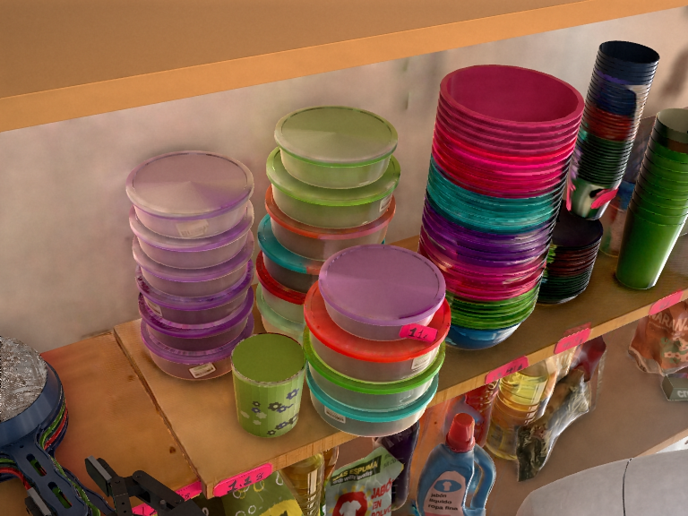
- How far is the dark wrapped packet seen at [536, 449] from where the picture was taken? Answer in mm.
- 1333 millimeters
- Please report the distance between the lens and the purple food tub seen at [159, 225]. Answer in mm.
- 837 millimeters
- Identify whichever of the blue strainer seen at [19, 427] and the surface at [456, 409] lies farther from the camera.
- The surface at [456, 409]
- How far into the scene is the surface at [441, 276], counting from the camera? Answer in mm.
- 860 millimeters
